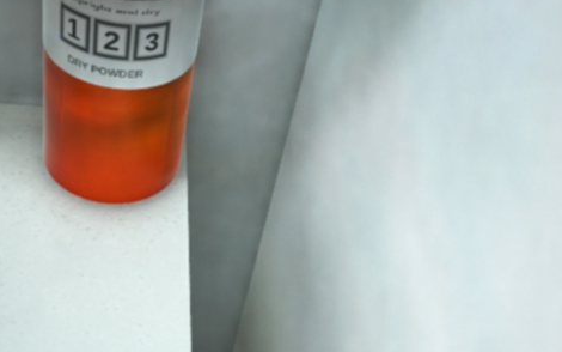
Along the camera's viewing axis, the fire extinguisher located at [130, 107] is eighteen inches out.
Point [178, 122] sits twenty inches from the camera.
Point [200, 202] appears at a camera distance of twenty-seven inches.
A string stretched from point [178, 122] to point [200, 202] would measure seven inches.
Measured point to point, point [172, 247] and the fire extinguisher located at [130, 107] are three inches apart.
